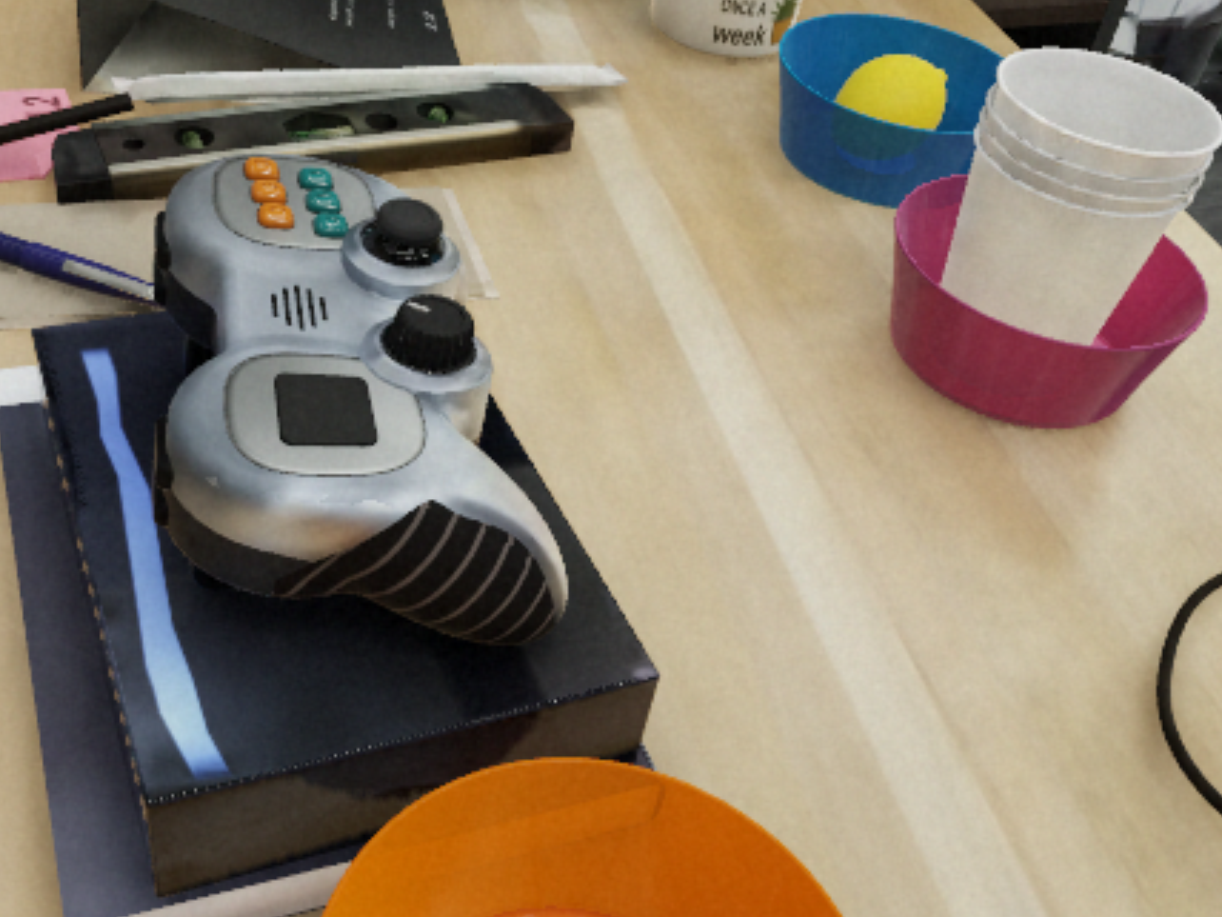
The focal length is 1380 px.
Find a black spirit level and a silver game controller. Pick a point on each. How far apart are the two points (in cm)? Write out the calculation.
Black spirit level: at (127, 172), depth ~ 55.5 cm
Silver game controller: at (366, 321), depth ~ 34.2 cm
Offset in the image plane ~ 14.5 cm
Depth offset = 55.5 - 34.2 = 21.3 cm
Straight-line distance = sqrt(offset in the image plane**2 + depth offset**2) = sqrt(14.5**2 + 21.3**2) = 25.8 cm
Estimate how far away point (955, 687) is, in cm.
42.1
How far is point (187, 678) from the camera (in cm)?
31.9
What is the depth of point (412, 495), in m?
0.299
